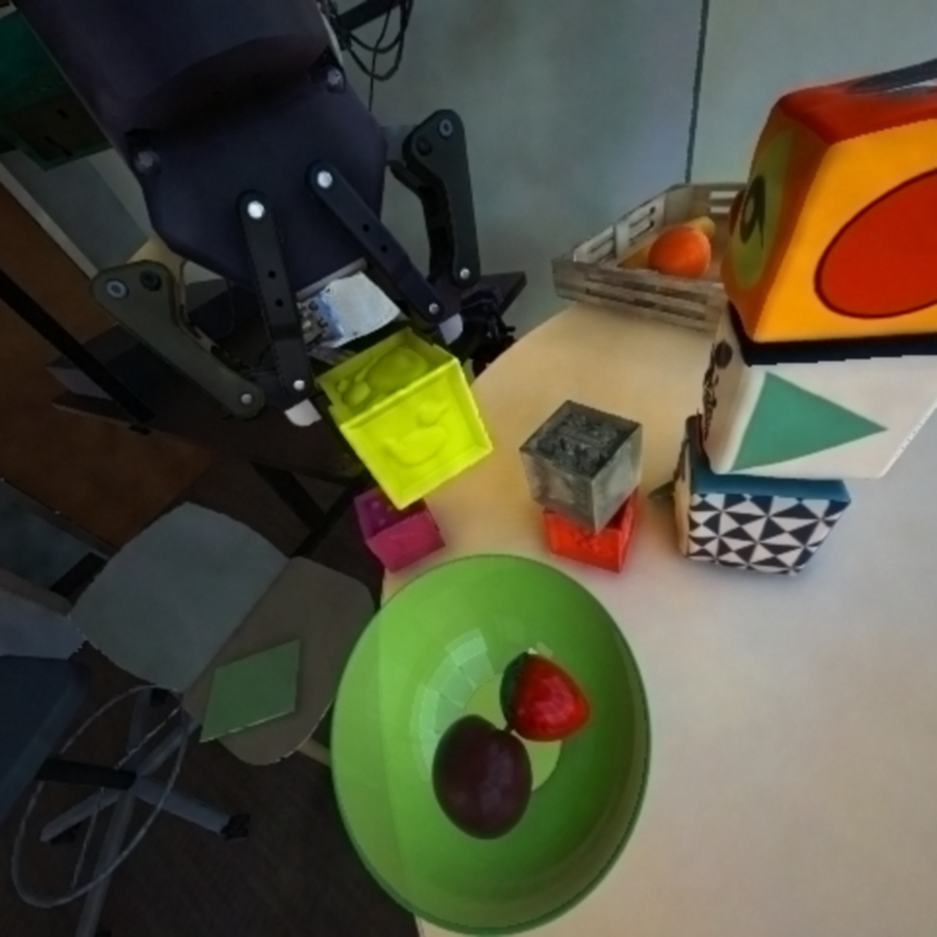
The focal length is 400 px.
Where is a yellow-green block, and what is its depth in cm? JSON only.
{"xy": [412, 444], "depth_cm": 17.4}
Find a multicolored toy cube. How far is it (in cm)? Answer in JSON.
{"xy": [865, 168], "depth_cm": 12.6}
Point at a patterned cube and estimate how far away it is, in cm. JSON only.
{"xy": [789, 432], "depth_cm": 19.7}
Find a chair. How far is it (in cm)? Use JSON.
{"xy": [215, 604], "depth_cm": 110.2}
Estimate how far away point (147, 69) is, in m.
0.097
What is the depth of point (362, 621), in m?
1.046
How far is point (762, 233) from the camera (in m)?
0.165
